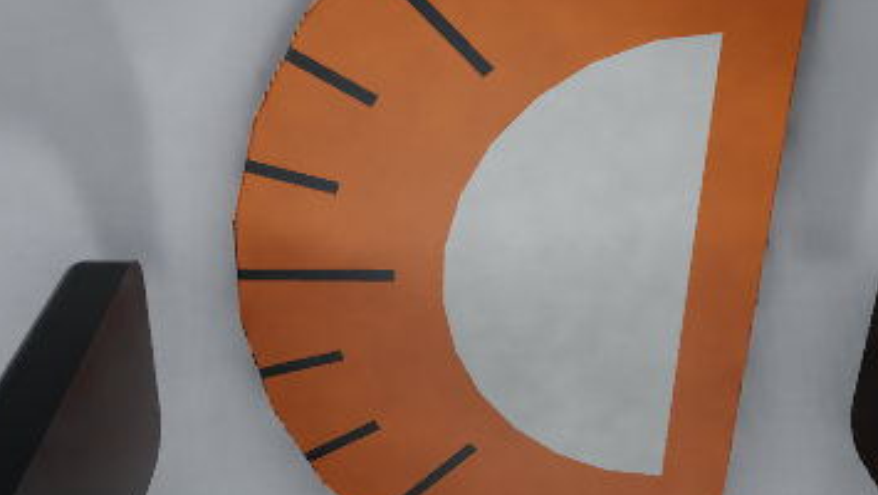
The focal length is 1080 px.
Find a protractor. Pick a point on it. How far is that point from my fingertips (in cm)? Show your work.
Where the fingertips would meet: pixel (503, 305), depth: about 10.9 cm
Protractor: pixel (451, 384), depth: about 11.9 cm
Ahead = object depth - fingertip depth = 11.9 - 10.9 = 1.0 cm
Right of the fingertips: about -0.5 cm
Down from the fingertips: about 0.9 cm
Distance = sqrt(ahead^2 + right^2 + down^2) = sqrt(1.0^2 + (-0.5)^2 + 0.9^2) = 1.4 cm
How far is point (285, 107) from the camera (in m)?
0.105
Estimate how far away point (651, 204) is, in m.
0.110
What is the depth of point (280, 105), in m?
0.105
